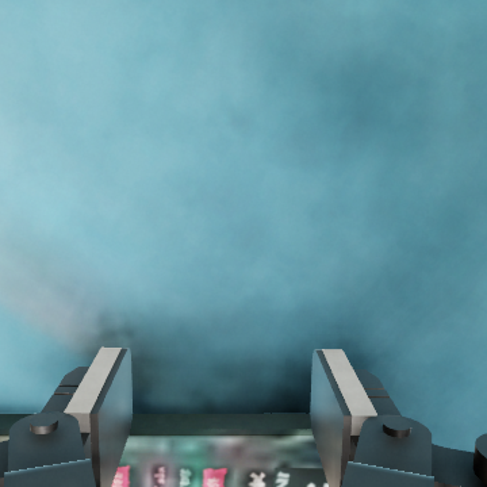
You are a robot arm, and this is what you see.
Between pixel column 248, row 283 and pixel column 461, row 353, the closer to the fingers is pixel column 248, row 283.
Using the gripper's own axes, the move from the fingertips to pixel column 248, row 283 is 7mm right, 25mm up and 12mm forward.
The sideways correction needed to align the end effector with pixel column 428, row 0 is 48mm right.
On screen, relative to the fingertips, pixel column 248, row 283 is higher.
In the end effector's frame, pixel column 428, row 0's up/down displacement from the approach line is 93mm up.
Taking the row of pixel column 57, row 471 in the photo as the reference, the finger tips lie above it.
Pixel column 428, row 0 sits 142mm from the camera.
